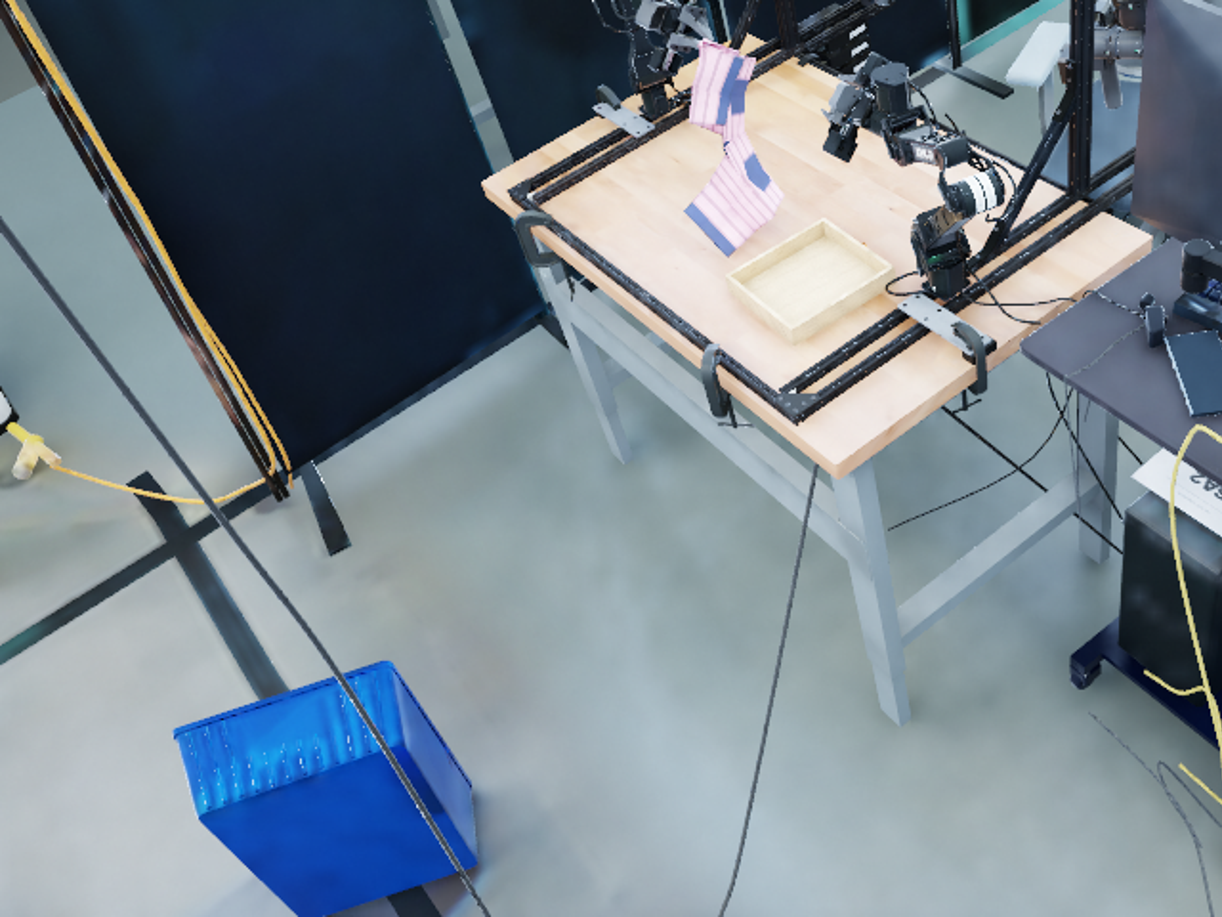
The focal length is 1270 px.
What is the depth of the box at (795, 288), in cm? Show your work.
Real size ≈ 24.5 cm
Opposite edges: (756, 313), (866, 245)
Size in the image = √((866 − 756)² + (313 − 245)²) = 129 px
Distance = focal length × real size / size in the image = 1270 × 24.5 / 129 = 241.2 cm
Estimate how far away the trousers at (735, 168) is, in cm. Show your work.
Real size ≈ 37.8 cm
Opposite edges: (731, 255), (742, 55)
Size in the image = √((742 − 731)² + (255 − 55)²) = 200 px
Distance = focal length × real size / size in the image = 1270 × 37.8 / 200 = 240.0 cm
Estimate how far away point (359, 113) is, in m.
3.147
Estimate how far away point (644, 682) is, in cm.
296.7
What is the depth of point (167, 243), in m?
2.997
